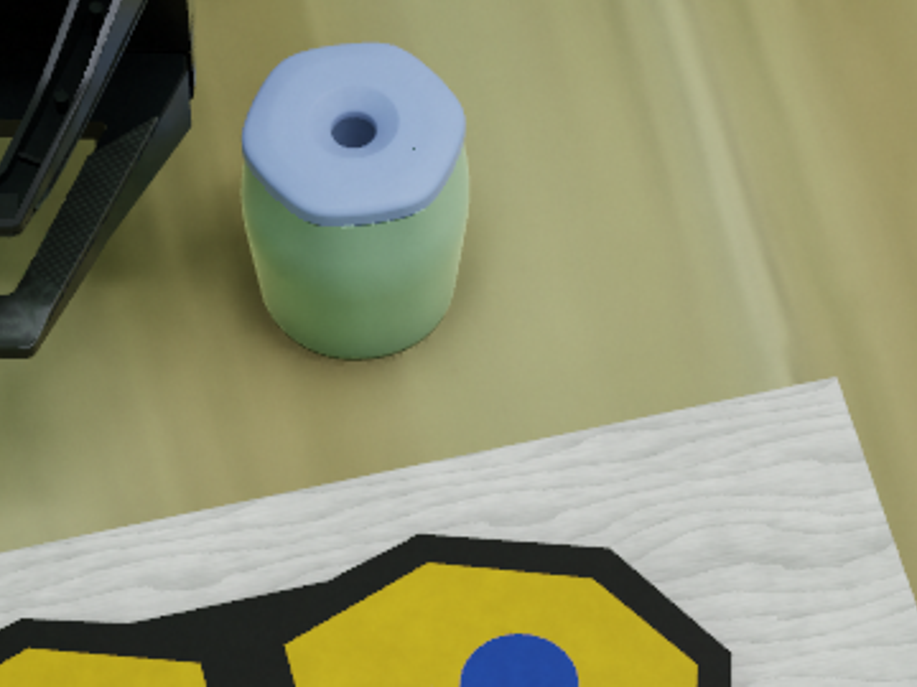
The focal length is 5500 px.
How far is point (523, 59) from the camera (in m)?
1.233
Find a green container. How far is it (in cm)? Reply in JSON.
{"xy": [309, 268], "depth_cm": 115.2}
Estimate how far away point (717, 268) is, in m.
1.201
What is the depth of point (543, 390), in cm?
118.0
